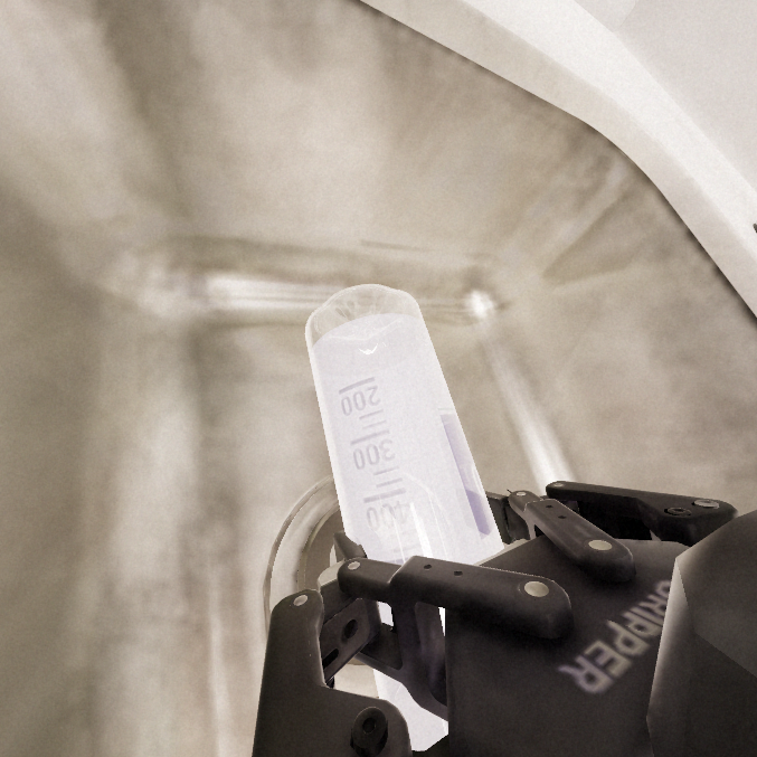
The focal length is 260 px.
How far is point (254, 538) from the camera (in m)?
0.137
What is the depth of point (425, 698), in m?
0.068
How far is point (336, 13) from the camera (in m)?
0.090
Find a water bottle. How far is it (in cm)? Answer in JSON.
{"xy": [395, 478], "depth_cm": 10.6}
